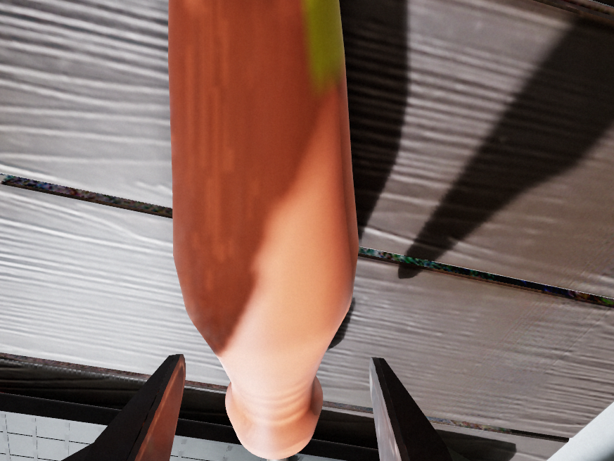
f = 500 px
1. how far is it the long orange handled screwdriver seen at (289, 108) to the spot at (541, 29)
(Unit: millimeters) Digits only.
48
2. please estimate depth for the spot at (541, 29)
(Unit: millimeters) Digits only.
81
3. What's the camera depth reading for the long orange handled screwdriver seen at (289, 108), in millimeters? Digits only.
58
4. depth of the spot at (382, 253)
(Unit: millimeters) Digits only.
111
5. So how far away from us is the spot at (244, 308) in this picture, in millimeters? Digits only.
73
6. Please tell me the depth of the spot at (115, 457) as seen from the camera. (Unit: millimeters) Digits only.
75
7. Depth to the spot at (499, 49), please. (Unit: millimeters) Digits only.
82
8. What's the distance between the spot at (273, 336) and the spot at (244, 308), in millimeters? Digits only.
8
